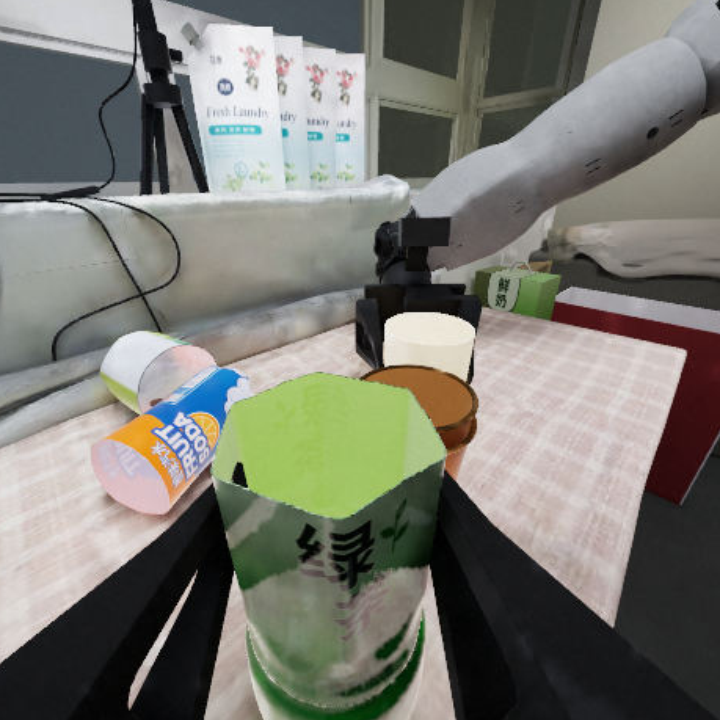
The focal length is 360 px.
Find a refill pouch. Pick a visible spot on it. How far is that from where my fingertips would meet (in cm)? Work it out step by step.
Where the fingertips would meet: at (332, 474), depth: about 11.6 cm
Refill pouch: at (217, 69), depth: about 52.7 cm
Forward = object depth - fingertip depth = 52.7 - 11.6 = 41.1 cm
Right of the fingertips: about -18.5 cm
Down from the fingertips: about -46.5 cm
Straight-line distance = sqrt(forward^2 + right^2 + down^2) = sqrt(41.1^2 + (-18.5)^2 + (-46.5)^2) = 64.8 cm
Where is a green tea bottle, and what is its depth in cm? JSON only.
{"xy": [338, 617], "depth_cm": 8.4}
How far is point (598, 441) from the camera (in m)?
0.315
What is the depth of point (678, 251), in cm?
98.3
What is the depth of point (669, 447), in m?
0.893
